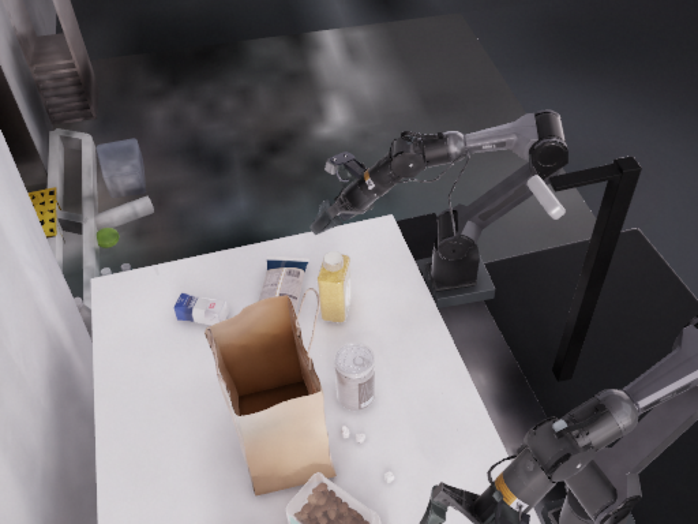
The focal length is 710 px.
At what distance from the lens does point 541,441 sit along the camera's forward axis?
34.38 inches

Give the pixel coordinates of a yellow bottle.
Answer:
(333,288)

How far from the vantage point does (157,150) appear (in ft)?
10.072

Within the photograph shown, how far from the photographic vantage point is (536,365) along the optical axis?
57.16 inches

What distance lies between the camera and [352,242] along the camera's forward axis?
5.362 ft

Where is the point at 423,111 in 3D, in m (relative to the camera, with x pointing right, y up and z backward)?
(0.337, 0.683, -3.211)

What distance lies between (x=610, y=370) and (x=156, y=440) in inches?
35.41

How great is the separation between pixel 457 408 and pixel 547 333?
0.315 metres

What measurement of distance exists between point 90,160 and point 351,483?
2.148m

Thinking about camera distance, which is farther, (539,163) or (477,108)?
(477,108)

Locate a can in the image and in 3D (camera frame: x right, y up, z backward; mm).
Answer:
(360, 356), at (21, -169, -1260)

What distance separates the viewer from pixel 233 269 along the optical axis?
5.204ft

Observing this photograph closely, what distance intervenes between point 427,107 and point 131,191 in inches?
53.49

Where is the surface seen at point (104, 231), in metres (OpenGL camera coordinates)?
(-0.912, 0.114, -2.639)

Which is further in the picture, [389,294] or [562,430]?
[389,294]

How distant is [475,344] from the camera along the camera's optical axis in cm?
145.4

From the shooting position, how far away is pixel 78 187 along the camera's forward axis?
2912mm

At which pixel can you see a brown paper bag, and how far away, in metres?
[269,426], 1.064 metres

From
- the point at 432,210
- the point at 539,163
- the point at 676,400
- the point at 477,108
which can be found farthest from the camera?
the point at 477,108

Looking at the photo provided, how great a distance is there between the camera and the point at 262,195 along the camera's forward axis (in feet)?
9.310
